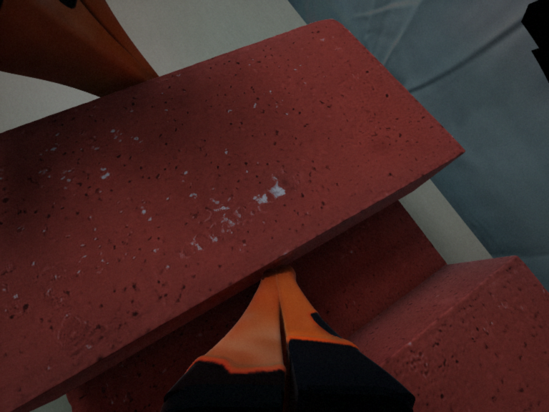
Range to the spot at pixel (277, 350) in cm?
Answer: 6 centimetres
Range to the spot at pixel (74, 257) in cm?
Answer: 10 centimetres
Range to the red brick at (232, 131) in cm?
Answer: 13 centimetres
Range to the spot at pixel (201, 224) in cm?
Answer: 11 centimetres
